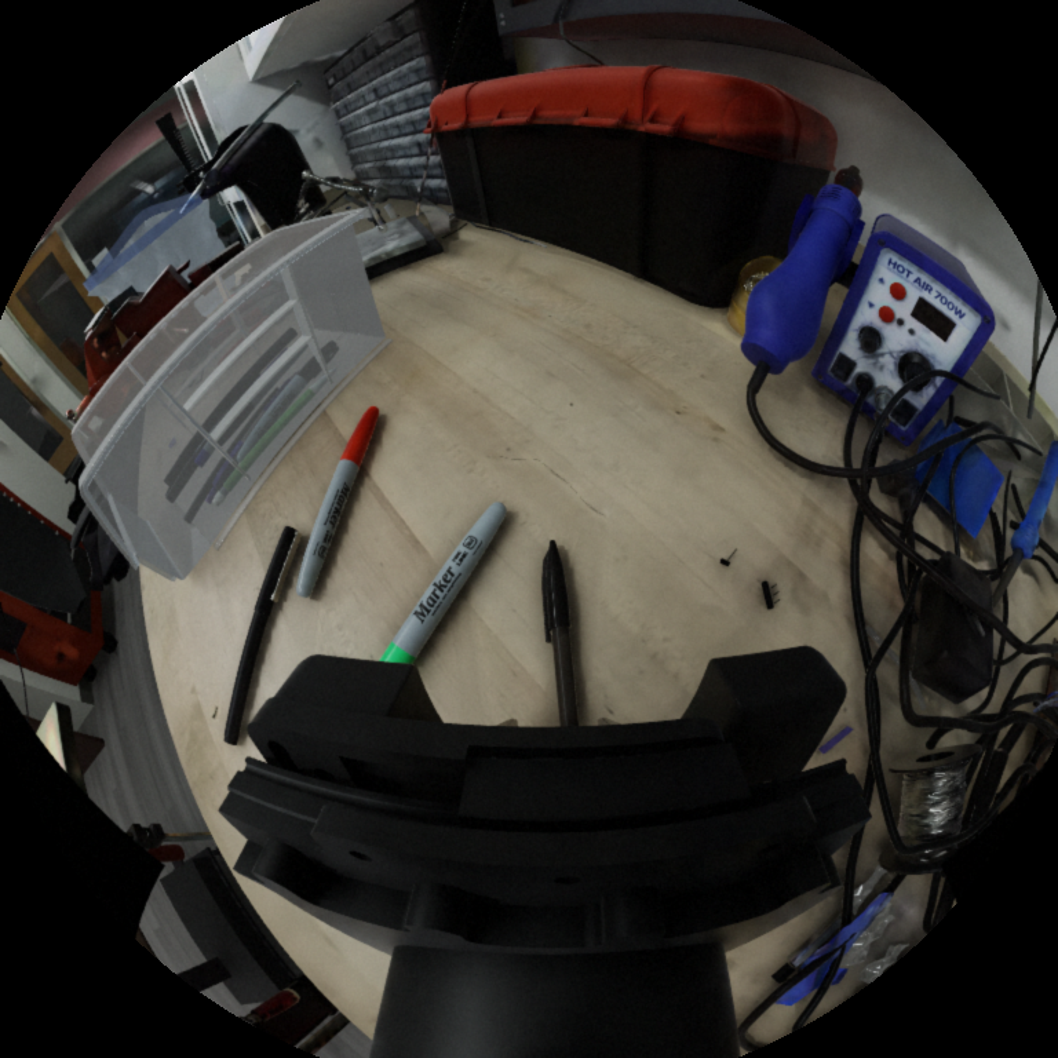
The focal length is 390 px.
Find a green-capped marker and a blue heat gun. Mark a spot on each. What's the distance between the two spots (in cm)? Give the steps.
Green-capped marker: at (475, 539), depth ~ 18.8 cm
Blue heat gun: at (794, 316), depth ~ 17.0 cm
Gap in the image plane ~ 22.4 cm
Depth gap = 18.8 - 17.0 = 1.8 cm
Distance = sqrt(gap in the image plane**2 + depth gap**2) = sqrt(22.4**2 + 1.8**2) = 22.5 cm
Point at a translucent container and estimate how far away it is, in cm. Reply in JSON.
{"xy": [276, 354], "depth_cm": 21.1}
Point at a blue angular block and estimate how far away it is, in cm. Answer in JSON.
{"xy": [971, 498], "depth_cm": 14.1}
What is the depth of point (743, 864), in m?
0.025
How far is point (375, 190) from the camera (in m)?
0.356
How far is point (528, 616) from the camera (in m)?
0.181
